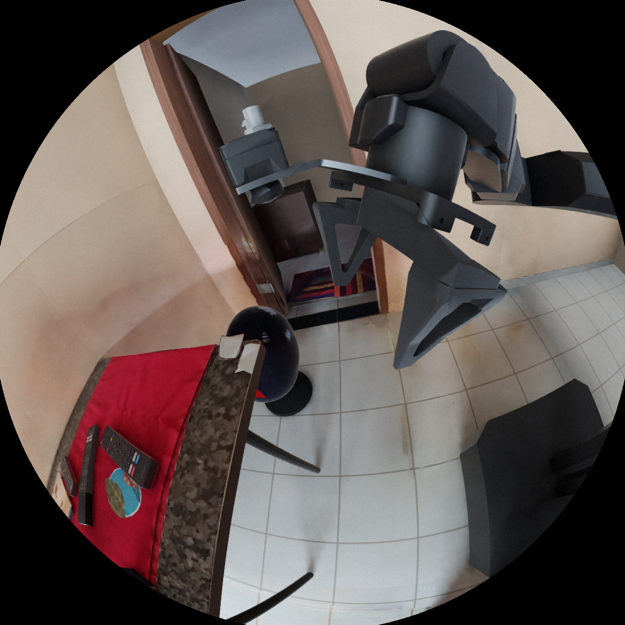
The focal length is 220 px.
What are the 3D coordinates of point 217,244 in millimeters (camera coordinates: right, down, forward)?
(-509, -363, 1061)

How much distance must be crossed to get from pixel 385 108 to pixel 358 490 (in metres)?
1.002

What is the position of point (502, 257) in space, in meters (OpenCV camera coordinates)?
(1.155, -0.334, 0.956)

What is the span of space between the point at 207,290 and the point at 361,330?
0.926 m

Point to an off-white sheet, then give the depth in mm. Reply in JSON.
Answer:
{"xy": [234, 342], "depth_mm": 342}

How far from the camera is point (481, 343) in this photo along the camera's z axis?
0.924 metres

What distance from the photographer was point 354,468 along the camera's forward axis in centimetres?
73.1

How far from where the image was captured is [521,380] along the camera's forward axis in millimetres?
688

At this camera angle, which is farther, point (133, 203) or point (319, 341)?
point (319, 341)

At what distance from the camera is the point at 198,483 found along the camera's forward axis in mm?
176

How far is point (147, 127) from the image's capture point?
0.584 meters

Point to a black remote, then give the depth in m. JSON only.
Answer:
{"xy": [94, 432], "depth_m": 0.246}

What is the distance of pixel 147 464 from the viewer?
181mm

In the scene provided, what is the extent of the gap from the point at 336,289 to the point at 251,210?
93.1 centimetres

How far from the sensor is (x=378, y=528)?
1.676 feet

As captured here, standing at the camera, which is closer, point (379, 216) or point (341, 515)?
point (379, 216)

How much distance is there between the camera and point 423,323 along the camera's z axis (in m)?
0.082

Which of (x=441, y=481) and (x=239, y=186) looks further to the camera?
(x=441, y=481)

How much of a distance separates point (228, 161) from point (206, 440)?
285 mm
